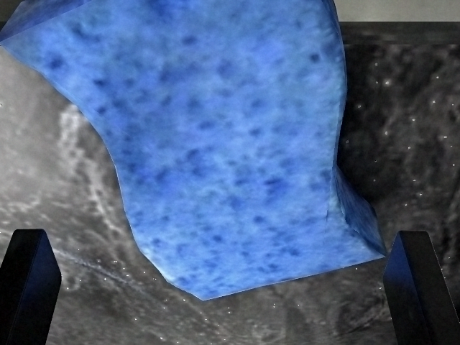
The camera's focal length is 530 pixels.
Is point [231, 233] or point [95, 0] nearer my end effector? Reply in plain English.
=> Closer one's point [231, 233].
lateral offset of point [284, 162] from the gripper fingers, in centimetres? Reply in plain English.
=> Probably 1.7 cm right.
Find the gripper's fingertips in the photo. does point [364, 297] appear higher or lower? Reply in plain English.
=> In the photo, point [364, 297] appears lower than the gripper's fingertips.
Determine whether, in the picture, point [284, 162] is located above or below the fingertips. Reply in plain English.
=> Point [284, 162] appears above the fingertips in the picture.
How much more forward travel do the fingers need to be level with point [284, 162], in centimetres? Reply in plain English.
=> 1.2 cm along the approach axis.
